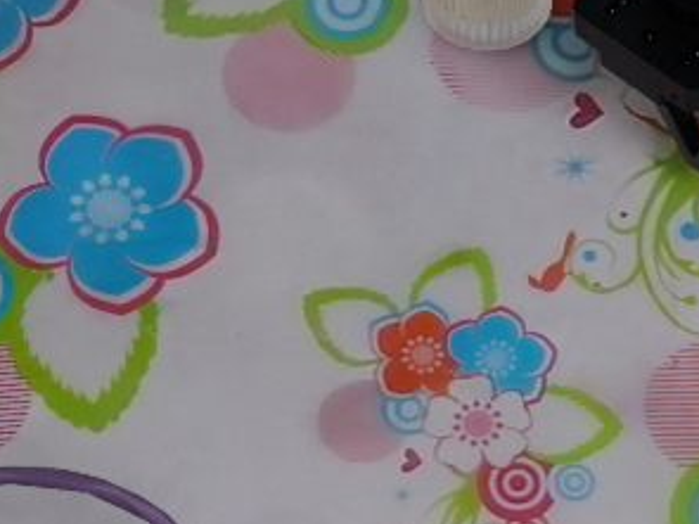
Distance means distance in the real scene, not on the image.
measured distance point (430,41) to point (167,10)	0.1 metres
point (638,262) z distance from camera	1.7 metres
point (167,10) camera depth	1.8 metres
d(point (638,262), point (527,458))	0.1 metres
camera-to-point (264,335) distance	1.7 metres
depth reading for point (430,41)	1.8 metres
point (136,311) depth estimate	1.7 metres
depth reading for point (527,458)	1.6 metres
